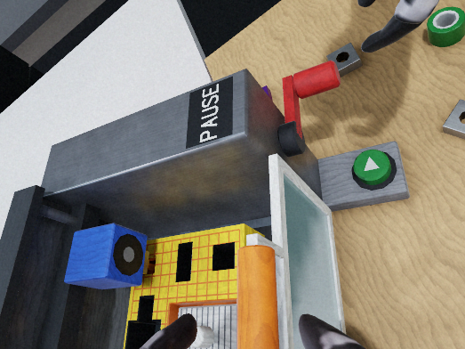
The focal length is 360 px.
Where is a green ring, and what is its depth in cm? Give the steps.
Pixel: (448, 22)
Edge pixels: (446, 7), (446, 46)
Size in pixels = 46 − 7 = 39 px
Physical size ≈ 3.5 cm
Depth = focal length × physical size ÷ size in pixels = 360 × 3.5 ÷ 39 = 32.3 cm
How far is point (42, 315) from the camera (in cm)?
26.9
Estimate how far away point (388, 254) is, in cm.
29.1
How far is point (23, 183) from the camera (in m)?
0.639
